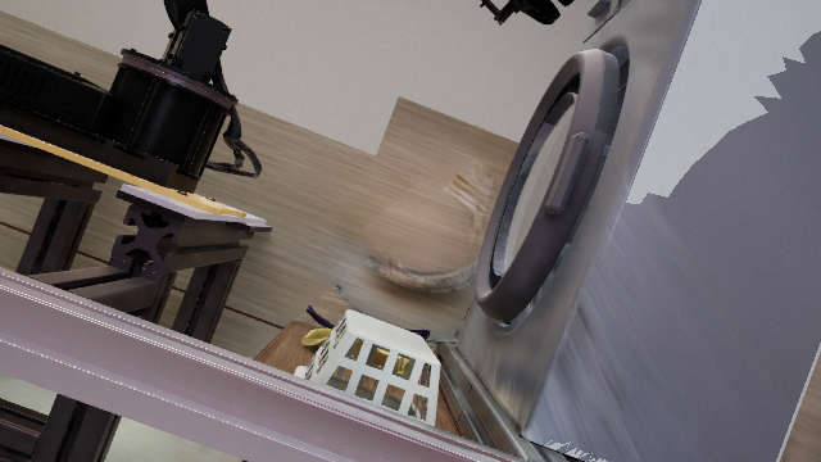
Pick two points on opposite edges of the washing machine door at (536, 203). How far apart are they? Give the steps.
Physical size ≈ 22.9 cm
Opposite edges: (484, 314), (609, 53)
Size in the image = √((609 − 484)² + (314 − 53)²) = 289 px
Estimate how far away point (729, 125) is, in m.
0.44
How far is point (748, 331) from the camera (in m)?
0.44
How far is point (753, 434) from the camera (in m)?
0.44
